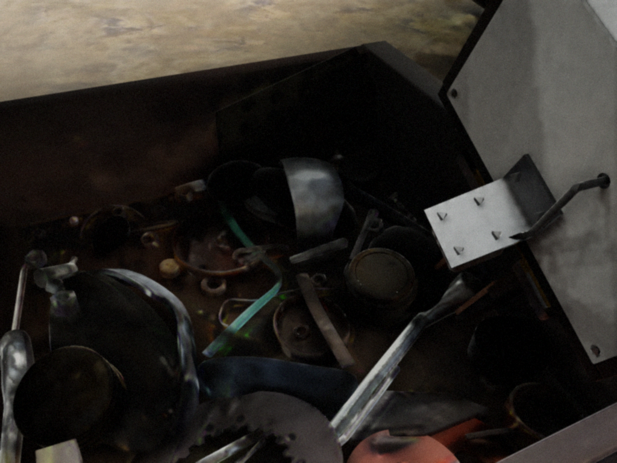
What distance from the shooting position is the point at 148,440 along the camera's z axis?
25.3 centimetres

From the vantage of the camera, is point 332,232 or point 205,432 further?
point 332,232

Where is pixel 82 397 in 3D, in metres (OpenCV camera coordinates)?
(-0.100, 0.073, 0.243)

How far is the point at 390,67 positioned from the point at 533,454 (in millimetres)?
273

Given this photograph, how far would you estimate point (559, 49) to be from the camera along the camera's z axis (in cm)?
18.8

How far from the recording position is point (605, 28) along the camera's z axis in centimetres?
17.2

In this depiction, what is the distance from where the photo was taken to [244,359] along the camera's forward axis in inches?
11.12

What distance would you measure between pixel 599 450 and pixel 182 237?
0.861 ft

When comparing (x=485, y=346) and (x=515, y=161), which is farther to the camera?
(x=485, y=346)

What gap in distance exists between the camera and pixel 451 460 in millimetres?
255

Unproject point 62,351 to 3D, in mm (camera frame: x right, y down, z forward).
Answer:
(-114, 56, 255)

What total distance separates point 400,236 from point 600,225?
0.160 meters

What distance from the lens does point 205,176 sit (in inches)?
15.77

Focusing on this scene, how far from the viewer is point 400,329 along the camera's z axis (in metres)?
0.318

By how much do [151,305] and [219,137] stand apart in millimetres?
126

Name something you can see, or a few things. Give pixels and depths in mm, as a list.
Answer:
- dark short cylinder (87, 406): 241 mm
- curved metal band (306, 174): 345 mm
- steel clutch plate (305, 440): 240 mm

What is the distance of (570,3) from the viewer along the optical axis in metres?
0.180

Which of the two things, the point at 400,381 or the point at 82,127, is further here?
the point at 82,127
